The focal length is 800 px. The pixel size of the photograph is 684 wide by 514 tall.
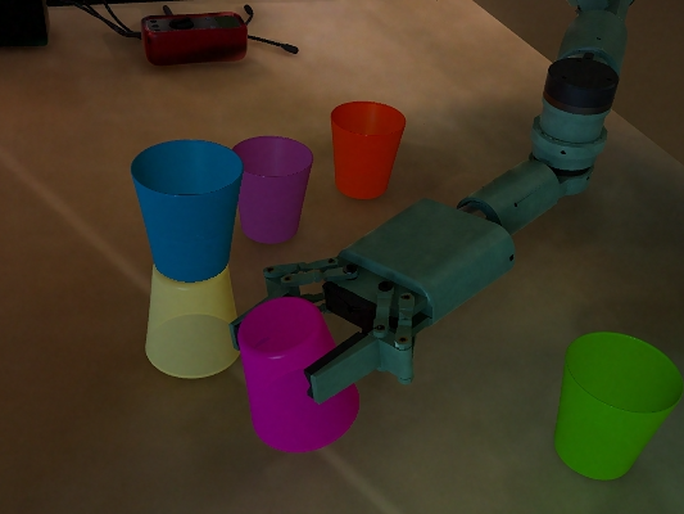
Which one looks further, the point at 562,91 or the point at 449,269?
the point at 562,91

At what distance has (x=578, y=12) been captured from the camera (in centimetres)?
90.9

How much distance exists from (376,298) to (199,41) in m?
0.654

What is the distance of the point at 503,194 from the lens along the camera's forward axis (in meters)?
0.637

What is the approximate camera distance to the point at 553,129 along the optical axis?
2.172 ft

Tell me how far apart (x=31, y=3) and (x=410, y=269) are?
775 mm

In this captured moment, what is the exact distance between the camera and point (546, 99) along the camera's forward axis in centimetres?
65.7

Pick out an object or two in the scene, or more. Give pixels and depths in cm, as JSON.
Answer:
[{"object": "red multimeter", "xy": [199, 40], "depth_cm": 107.6}, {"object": "magenta plastic cup", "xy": [293, 328], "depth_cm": 50.8}, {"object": "blue plastic cup", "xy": [184, 238], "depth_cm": 54.8}, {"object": "pale yellow plastic cup", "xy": [185, 310], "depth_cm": 58.8}, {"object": "green plastic cup", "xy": [606, 406], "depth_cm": 51.7}, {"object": "purple plastic cup", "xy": [270, 186], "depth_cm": 71.9}]

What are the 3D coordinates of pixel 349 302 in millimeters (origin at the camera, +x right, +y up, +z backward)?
(5, -32, -559)

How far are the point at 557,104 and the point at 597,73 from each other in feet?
0.133

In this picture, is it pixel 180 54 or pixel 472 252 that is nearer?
pixel 472 252

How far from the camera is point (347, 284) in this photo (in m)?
0.568

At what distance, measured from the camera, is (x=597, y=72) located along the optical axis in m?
0.648

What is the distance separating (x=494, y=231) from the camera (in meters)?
0.592

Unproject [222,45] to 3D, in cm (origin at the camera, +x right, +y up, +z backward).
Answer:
(-16.4, 29.0, -108.9)

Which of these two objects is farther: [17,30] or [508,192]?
[17,30]

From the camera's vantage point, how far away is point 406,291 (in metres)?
0.555

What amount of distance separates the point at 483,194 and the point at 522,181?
4.0 cm
